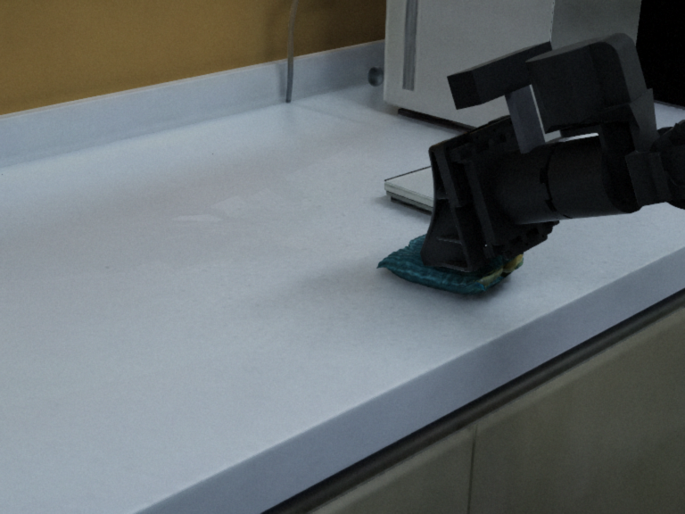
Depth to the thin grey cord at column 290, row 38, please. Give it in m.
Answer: 1.391 m.
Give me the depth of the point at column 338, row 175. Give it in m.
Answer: 1.187 m.
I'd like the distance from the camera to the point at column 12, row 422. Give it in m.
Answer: 0.728 m.
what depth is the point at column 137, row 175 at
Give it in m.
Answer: 1.174 m.
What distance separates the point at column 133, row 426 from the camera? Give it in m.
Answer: 0.727 m.
